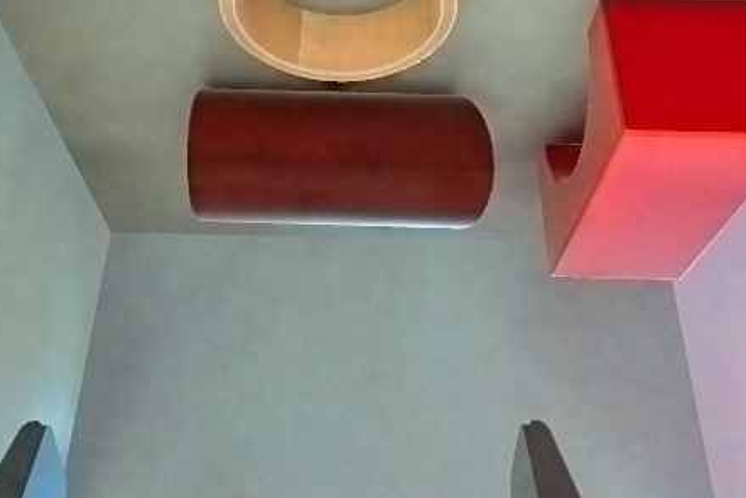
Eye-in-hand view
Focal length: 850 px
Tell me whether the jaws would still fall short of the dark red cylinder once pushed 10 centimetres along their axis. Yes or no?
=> No
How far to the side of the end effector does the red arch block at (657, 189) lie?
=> Right 6 centimetres
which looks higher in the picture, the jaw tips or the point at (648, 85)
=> The point at (648, 85)
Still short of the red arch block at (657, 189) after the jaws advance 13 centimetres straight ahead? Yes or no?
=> No
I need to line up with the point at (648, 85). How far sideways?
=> Right 6 centimetres
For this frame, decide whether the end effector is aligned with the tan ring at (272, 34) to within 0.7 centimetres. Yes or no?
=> No
